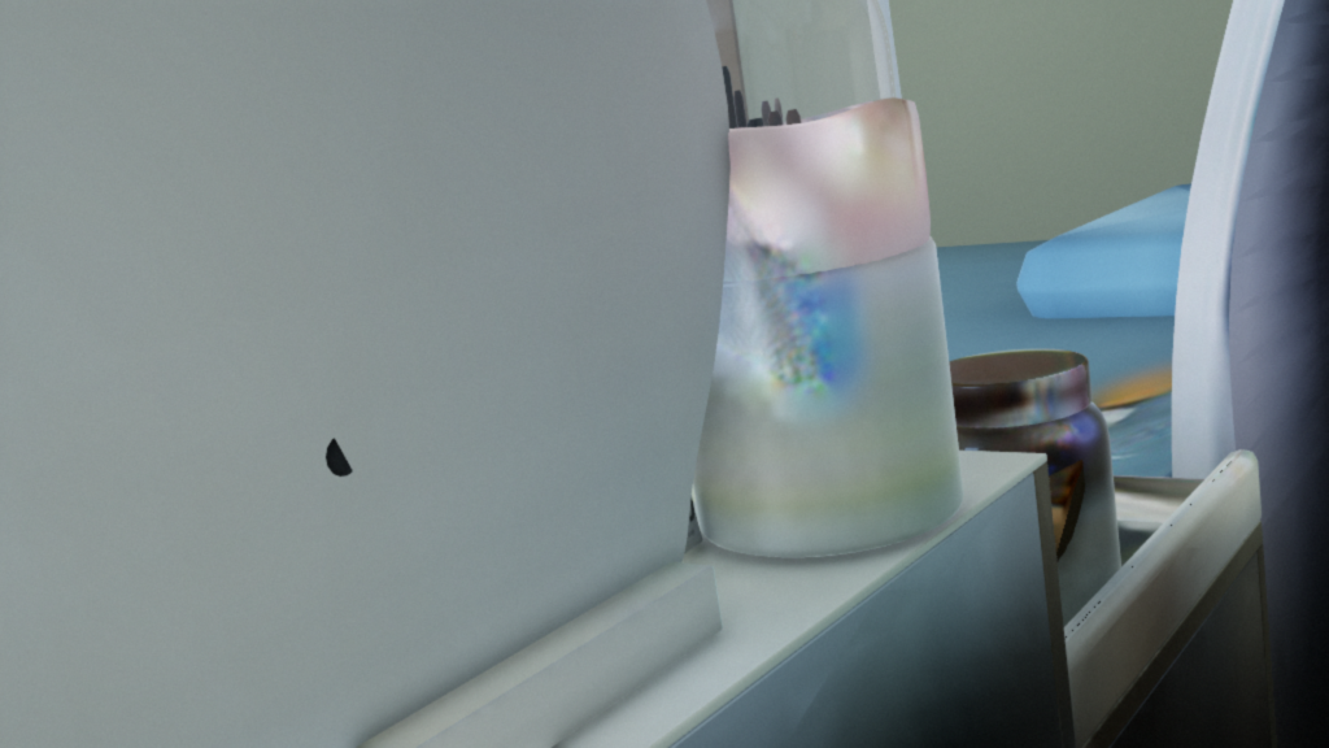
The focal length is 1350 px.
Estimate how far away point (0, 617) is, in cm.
28.3
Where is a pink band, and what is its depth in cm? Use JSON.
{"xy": [801, 178], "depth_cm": 48.9}
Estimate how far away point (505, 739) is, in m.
0.38
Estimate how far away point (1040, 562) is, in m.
0.61
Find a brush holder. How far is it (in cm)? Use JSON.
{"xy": [845, 395], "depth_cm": 50.4}
